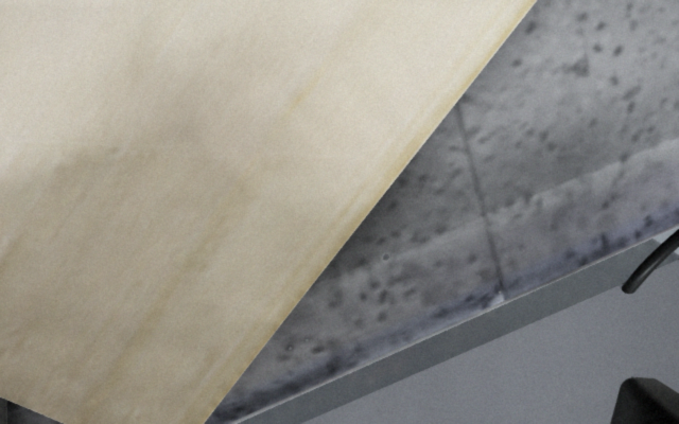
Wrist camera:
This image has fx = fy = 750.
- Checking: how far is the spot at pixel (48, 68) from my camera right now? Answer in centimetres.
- About 8.9 cm
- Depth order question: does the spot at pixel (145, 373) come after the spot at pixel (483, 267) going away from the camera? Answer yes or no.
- No
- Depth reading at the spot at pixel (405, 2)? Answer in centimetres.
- About 9.7 cm
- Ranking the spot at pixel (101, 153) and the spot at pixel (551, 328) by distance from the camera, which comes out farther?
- The spot at pixel (551, 328)
